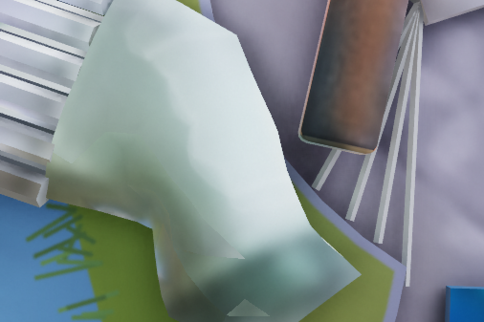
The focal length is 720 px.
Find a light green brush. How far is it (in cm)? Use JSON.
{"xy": [193, 169], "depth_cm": 14.0}
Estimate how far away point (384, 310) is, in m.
0.17
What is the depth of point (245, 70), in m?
0.15
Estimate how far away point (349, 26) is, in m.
0.16
